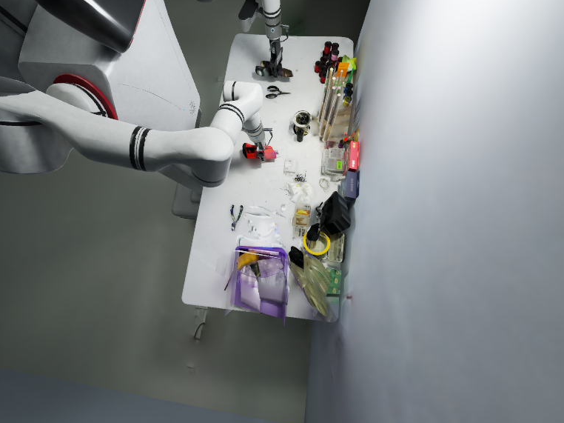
Where along the depth axis is the black container at pixel column 331, row 217, counting from the camera?
A) 150.8 cm B) 97.8 cm C) 63.4 cm
=> C)
The long rod at pixel column 334, row 112 — depth?
A) 36.0 cm B) 61.5 cm
=> B)
What's the depth of the spot at pixel column 279, row 295 in this frame?
A) 14.5 cm B) 6.8 cm C) 65.9 cm D) 30.9 cm
=> C)
I'd like the distance from the camera to the spot at pixel column 376, row 36.
A) 6.7 cm B) 63.6 cm C) 30.1 cm D) 14.2 cm
=> B)
Please report the distance between the lens and the purple plastic box at pixel column 235, row 298.
A) 323.0 cm B) 150.1 cm C) 695.2 cm D) 69.8 cm
=> D)
Is the distance from the camera to the spot at pixel column 186, row 184 smaller than the distance from the camera to the spot at pixel column 400, row 314?
A) No B) Yes
=> A)
Is the distance from the camera to the spot at pixel column 13, row 61 greater than the distance to the spot at pixel column 249, row 363?
A) Yes B) No
=> B)
